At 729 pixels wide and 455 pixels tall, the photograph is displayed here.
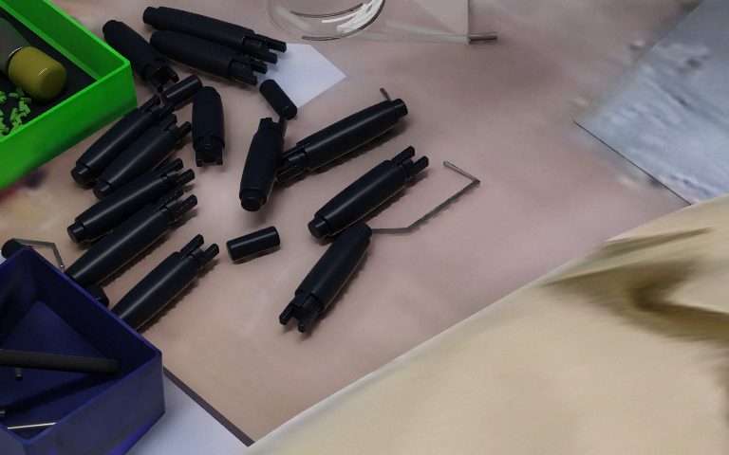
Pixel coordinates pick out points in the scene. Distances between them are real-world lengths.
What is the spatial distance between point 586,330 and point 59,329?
281mm

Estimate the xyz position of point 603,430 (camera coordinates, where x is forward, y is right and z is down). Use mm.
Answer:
(794, 97, 83)

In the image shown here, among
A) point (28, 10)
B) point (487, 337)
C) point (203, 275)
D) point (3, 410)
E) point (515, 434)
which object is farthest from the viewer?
point (28, 10)

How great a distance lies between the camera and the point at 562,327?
0.874 metres

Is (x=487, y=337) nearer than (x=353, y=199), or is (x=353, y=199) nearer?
(x=487, y=337)

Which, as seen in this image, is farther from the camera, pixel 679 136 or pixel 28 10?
pixel 28 10

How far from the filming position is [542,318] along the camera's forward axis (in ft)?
2.914

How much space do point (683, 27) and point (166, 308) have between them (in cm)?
34.4

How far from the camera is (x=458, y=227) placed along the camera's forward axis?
102.4 cm

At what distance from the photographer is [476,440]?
81.3 cm

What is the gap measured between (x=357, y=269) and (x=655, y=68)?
8.55 inches

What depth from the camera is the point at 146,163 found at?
41.36 inches

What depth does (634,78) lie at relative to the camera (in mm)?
1089

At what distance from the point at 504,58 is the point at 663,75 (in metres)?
0.090

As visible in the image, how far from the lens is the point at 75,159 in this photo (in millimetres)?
1074

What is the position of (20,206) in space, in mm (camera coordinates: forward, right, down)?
(1052, -185, -12)

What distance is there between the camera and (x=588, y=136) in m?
1.064

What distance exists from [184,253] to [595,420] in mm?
281

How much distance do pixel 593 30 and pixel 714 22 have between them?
0.225ft

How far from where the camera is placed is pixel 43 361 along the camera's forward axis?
0.935m

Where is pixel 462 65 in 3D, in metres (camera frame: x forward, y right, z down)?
(1.107, 0.056, -0.092)

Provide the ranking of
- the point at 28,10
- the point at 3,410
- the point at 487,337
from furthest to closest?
1. the point at 28,10
2. the point at 3,410
3. the point at 487,337

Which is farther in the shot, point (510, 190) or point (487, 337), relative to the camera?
point (510, 190)
